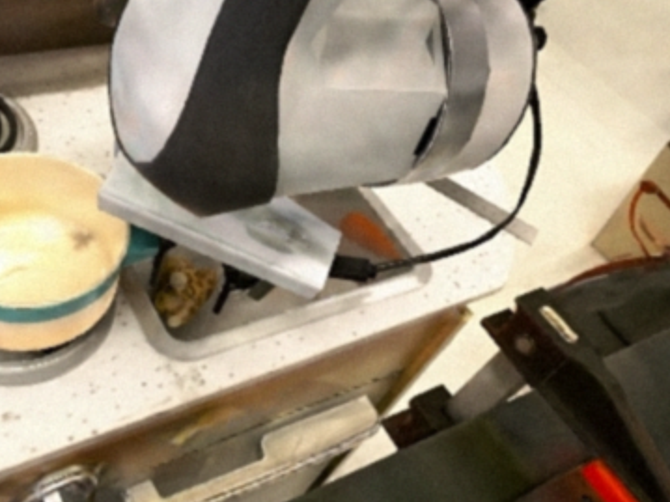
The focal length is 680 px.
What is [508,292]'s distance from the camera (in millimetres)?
1470

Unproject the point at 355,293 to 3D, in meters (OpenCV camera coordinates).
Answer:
(0.013, 0.033, 0.534)

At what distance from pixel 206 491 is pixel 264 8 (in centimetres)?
42.4

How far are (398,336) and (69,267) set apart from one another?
263mm

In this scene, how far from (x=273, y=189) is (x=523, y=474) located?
6.36 inches

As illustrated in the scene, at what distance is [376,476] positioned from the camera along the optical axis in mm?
279

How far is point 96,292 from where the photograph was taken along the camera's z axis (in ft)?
1.21

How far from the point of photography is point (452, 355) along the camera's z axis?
1.31 m

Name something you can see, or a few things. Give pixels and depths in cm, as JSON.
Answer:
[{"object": "cream pot", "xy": [17, 273], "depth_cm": 41.5}]

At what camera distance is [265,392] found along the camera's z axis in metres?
0.49

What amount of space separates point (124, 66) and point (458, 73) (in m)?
0.12

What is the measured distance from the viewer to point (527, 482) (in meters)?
0.30

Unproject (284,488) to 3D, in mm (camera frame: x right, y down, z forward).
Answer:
(-59, 269, 770)

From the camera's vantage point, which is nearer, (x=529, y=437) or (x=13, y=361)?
(x=529, y=437)

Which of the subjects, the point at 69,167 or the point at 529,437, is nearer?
the point at 529,437

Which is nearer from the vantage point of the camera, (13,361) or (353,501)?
(353,501)

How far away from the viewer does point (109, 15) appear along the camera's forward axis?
0.55 meters

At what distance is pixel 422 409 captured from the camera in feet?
1.22
